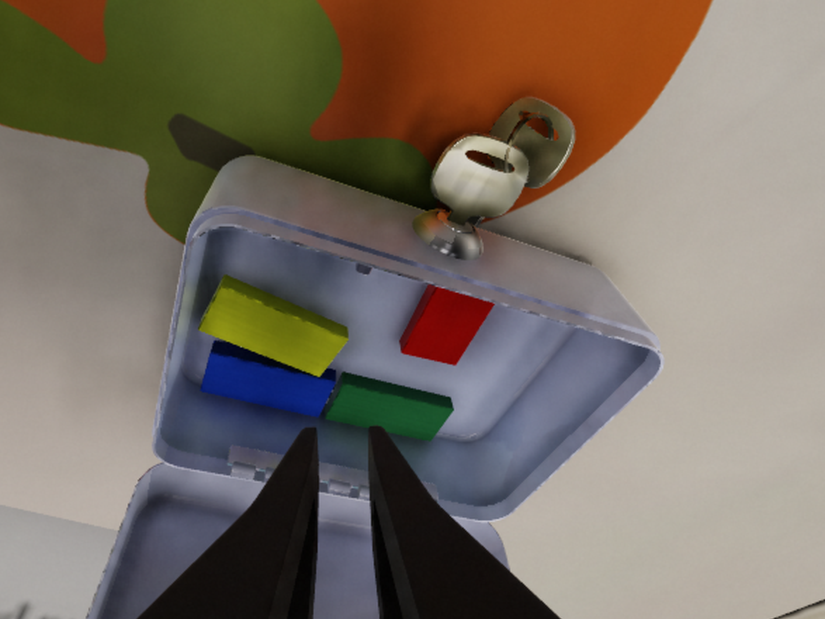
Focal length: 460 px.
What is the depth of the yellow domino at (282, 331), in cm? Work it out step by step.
Physical size ≈ 4.5 cm
Edges: (210, 301), (337, 355)
Size in pixels = √((337 - 210)² + (355 - 301)²) = 138 px
Depth = focal length × physical size / size in pixels = 460 × 4.5 / 138 = 15.0 cm
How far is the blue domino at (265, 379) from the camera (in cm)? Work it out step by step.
Physical size ≈ 4.4 cm
Edges: (206, 365), (328, 395)
Size in pixels = √((328 - 206)² + (395 - 365)²) = 126 px
Depth = focal length × physical size / size in pixels = 460 × 4.4 / 126 = 16.1 cm
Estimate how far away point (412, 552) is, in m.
0.059
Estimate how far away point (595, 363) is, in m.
0.145
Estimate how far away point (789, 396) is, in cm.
19.0
